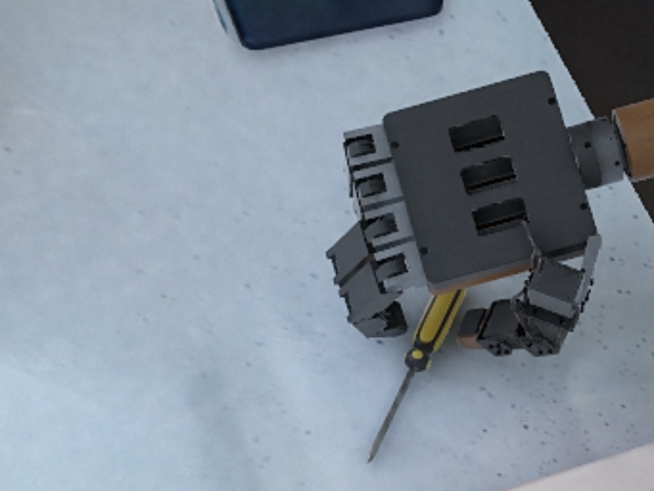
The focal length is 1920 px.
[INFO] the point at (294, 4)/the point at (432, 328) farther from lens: The point at (294, 4)
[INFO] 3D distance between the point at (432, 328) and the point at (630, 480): 0.20 meters
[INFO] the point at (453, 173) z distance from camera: 1.29 meters
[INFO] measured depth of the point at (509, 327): 1.34 meters
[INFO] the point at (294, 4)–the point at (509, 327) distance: 0.40 meters
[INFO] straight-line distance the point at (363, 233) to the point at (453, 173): 0.07 meters
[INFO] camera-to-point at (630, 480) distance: 1.27 meters
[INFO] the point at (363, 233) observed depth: 1.30 meters
